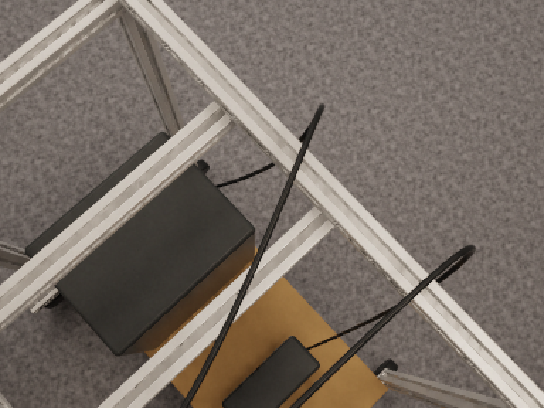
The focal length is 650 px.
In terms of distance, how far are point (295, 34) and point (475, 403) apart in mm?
754

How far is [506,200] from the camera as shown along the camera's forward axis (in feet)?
3.617

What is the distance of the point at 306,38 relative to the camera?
1.149 metres

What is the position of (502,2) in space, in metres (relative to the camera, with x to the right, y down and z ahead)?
(0.415, -0.364, 1.173)

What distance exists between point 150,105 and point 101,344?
0.406 metres

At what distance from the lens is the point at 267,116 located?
0.446 meters

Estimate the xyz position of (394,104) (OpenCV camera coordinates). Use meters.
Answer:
(0.213, -0.173, 1.130)

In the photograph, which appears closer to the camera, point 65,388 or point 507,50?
point 65,388

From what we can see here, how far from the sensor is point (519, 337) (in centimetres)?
105.8

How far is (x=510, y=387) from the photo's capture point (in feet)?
1.363

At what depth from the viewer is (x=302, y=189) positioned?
1.476ft

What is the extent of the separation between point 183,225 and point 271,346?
313mm

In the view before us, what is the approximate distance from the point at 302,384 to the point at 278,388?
3.5cm

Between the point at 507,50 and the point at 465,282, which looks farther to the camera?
the point at 507,50

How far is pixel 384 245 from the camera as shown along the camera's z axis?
1.432ft

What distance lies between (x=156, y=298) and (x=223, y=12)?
629mm

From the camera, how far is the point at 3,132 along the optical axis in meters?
1.100

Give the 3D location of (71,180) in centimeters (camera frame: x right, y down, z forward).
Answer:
(-33.4, -3.9, 108.8)

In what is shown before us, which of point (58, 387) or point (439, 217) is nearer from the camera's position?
point (58, 387)

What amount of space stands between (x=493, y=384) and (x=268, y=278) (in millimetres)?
161

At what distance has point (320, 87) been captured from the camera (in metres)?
1.132
